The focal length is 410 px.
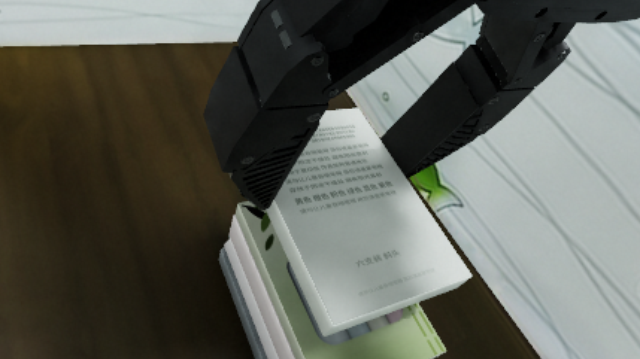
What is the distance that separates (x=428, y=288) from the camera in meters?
0.18

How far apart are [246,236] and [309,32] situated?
0.469ft

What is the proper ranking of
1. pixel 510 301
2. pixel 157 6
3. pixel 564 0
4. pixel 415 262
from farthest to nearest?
pixel 157 6, pixel 510 301, pixel 415 262, pixel 564 0

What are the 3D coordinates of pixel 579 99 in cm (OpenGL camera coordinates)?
(16.0, 4.8, -27.0)

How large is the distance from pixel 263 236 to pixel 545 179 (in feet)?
0.69

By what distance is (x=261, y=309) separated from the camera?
222 mm

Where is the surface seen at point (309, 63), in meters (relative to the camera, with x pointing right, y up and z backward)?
(-0.003, 0.029, -0.108)

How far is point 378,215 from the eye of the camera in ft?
0.64

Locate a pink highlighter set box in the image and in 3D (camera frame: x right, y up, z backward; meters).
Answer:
(255, 283), at (-0.037, -0.061, -0.224)

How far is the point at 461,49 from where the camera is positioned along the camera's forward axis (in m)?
0.34

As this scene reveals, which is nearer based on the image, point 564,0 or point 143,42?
point 564,0

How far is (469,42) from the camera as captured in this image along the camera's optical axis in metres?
0.33

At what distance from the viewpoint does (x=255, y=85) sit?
0.12 metres

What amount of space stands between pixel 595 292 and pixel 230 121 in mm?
282

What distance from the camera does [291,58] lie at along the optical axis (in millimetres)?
108

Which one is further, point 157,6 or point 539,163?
point 157,6

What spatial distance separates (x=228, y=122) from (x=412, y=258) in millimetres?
104

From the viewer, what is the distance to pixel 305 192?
0.624 feet
